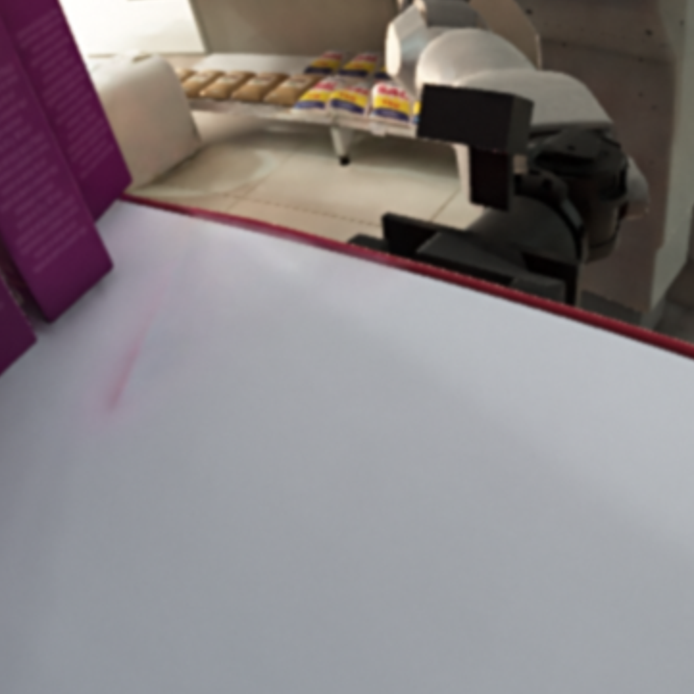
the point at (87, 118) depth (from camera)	30 cm
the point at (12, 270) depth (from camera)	25 cm
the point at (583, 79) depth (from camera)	84 cm
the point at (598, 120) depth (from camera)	44 cm
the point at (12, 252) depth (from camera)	24 cm
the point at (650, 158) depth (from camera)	84 cm
